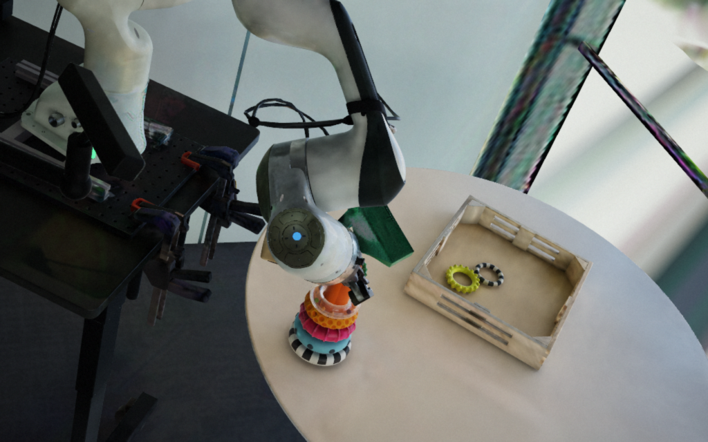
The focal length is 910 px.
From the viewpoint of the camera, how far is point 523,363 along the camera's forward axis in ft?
5.329

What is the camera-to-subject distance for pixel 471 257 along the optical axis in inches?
70.76

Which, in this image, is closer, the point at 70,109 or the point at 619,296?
the point at 70,109

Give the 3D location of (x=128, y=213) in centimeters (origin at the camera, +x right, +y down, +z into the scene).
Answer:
(-39.1, -1.4, 157.8)

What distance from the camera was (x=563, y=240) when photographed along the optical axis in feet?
6.350

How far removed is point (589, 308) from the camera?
5.878 feet

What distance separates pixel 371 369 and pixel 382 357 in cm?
3.8

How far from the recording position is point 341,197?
1.116 m

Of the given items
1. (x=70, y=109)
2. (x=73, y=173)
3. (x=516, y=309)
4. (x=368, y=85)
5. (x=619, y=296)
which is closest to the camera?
(x=73, y=173)

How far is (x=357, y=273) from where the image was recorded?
1.337m

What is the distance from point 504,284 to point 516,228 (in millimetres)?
193

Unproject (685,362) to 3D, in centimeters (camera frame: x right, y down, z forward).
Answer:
(63.8, 27.2, 175.3)

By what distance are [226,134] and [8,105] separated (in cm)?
41.6

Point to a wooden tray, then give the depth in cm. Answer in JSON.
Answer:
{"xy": [527, 302], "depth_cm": 174.6}

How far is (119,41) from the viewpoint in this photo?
4.827 feet

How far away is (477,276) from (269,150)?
28.74 inches

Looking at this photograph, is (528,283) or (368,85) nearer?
(368,85)

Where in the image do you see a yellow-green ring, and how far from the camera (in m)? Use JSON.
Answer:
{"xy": [451, 279], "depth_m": 1.712}

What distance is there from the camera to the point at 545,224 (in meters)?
1.959
